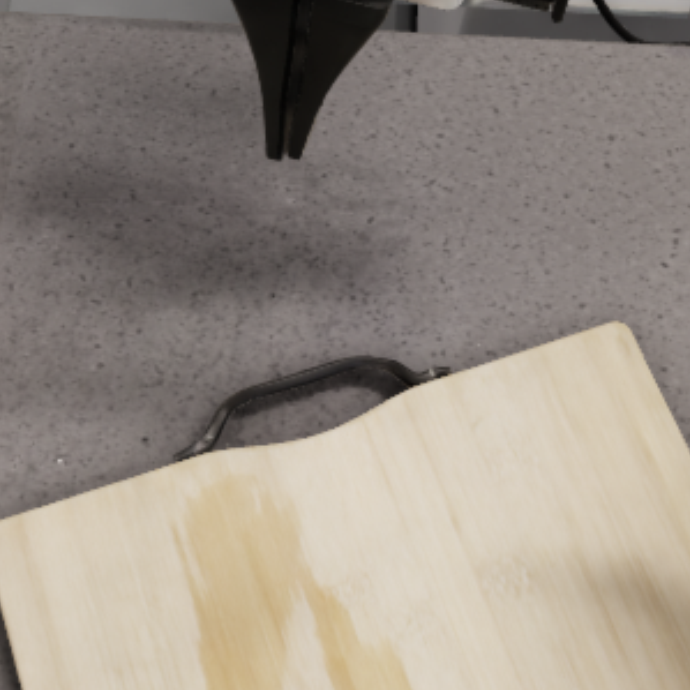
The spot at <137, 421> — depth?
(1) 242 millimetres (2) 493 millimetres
2

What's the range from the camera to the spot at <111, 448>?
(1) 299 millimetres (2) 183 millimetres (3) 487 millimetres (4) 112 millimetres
3

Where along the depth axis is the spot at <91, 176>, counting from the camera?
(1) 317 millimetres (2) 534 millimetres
2

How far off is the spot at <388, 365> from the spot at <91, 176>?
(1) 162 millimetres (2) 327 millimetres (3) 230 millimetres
1

